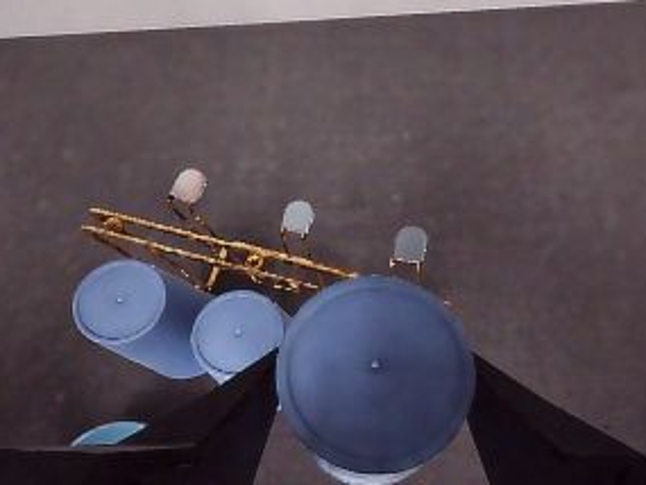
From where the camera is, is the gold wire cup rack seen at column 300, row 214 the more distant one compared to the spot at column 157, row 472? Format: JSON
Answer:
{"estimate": true}
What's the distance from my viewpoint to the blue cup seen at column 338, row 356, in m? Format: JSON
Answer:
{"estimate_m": 0.094}
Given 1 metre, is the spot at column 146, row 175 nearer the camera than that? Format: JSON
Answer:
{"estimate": true}
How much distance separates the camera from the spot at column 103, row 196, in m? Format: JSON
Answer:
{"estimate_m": 0.461}
